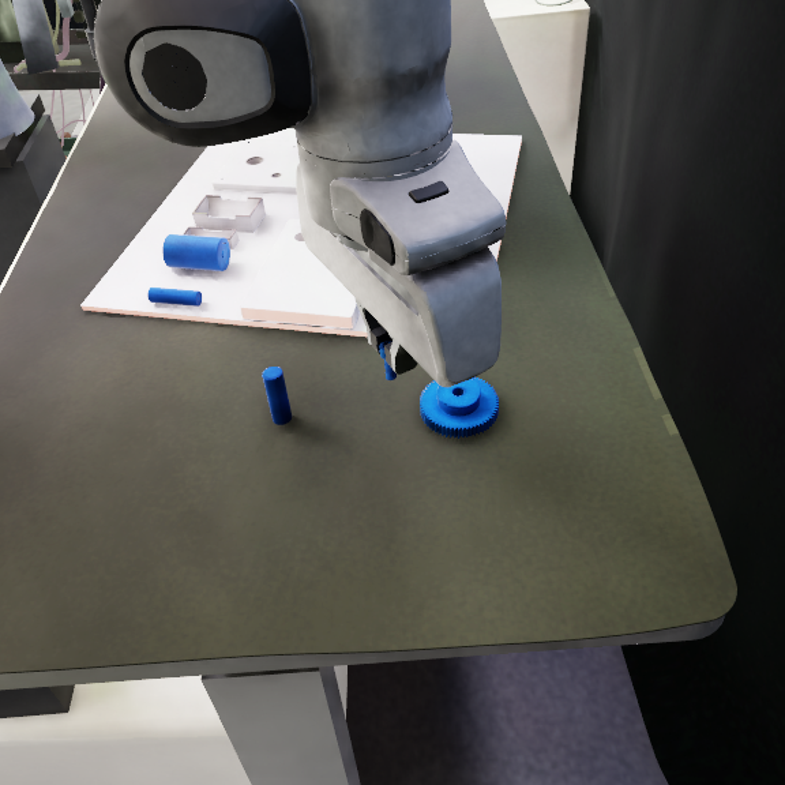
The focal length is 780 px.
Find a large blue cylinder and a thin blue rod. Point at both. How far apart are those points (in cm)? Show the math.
Large blue cylinder: pixel (210, 258), depth ≈ 75.6 cm
Thin blue rod: pixel (179, 299), depth ≈ 73.1 cm
Gap across the image ≈ 4.9 cm
Depth gap = 75.6 - 73.1 = 2.5 cm
Total distance = √(gap across the image² + depth gap²) = √(4.9² + 2.5²) = 5.5 cm
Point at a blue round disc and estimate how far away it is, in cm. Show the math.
Position in the image: (447, 414)
Edge pixels: (420, 411), (498, 405)
Size in the image = √((498 - 420)² + (411 - 405)²) = 78 px
True size ≈ 6.1 cm
Distance from the camera = focal length × true size / size in the image = 780 × 6.1 / 78 = 61.0 cm
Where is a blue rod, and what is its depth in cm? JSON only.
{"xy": [269, 379], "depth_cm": 59.1}
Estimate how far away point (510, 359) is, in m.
0.659
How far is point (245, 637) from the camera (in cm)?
49.2
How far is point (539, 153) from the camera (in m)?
0.913
